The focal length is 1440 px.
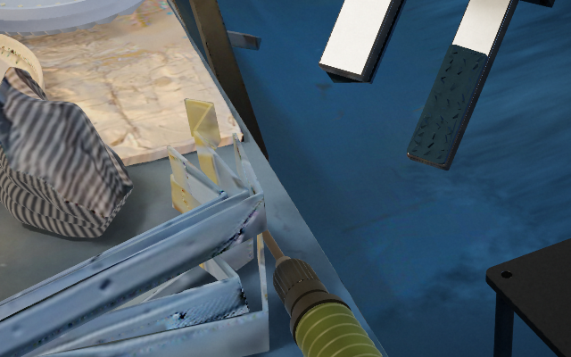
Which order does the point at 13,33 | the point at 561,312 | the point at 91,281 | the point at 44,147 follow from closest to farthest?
the point at 91,281
the point at 44,147
the point at 13,33
the point at 561,312

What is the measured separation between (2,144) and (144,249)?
13.8 centimetres

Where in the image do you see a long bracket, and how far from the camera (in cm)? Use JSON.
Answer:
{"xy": [232, 225], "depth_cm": 69.7}

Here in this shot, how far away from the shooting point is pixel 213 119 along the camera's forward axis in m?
0.745

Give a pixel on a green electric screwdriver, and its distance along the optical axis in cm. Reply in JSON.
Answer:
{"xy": [293, 278], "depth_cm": 70.9}

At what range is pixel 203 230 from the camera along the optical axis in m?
0.686

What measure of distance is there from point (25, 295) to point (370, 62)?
8.24 inches

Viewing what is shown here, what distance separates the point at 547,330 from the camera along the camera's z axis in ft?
4.731

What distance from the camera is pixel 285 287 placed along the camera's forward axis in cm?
71.0

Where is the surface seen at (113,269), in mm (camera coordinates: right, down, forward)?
(-79, 42, 658)

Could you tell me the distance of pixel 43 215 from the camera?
2.561 feet

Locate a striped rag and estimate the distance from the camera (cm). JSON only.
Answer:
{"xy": [45, 176], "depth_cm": 75.8}

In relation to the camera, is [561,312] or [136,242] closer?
[136,242]

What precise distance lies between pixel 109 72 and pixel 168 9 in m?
0.088

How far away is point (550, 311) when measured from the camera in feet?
4.810

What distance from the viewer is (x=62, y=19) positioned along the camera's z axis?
93.2 cm

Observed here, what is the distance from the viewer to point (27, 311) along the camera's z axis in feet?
2.077

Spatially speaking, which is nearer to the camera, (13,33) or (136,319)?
(136,319)

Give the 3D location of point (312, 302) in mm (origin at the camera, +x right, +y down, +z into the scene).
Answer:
(13, 59, 684)

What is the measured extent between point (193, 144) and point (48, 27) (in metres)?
0.157
